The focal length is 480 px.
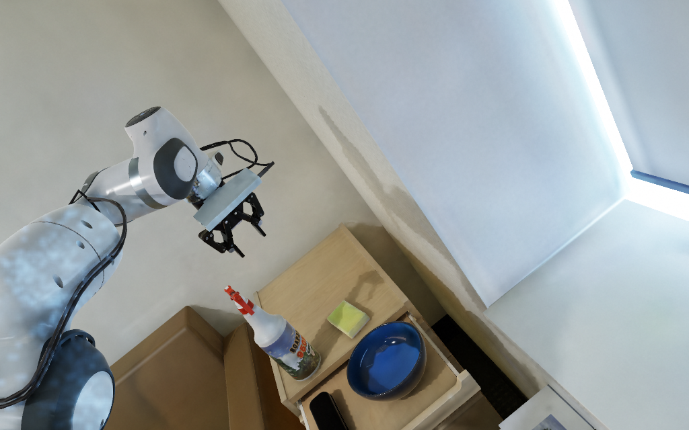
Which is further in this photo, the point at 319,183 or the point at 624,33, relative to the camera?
the point at 319,183

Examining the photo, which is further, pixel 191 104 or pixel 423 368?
pixel 191 104

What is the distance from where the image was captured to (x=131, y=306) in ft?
5.082

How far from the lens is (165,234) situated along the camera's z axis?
1506mm

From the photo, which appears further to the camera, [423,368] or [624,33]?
[423,368]

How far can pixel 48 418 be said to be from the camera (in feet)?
1.435

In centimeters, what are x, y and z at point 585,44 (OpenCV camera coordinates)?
(39.6, -28.2, 78.9)

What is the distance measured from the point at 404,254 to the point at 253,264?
553 millimetres

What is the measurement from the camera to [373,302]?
1226 millimetres

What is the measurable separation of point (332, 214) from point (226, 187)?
0.794m

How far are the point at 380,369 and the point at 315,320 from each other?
0.293 m

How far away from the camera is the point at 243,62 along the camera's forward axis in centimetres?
141.0

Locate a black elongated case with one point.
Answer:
[319, 408]

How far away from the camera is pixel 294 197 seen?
62.56 inches

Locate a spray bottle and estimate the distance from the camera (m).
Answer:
(301, 358), 1.126 m

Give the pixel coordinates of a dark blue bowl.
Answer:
(382, 351)

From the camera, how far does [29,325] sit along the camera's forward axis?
0.476 m

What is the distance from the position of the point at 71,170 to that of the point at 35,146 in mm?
107

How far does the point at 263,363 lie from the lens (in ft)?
4.873

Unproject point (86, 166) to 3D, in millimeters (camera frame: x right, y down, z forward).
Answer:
(-742, -140, 1378)
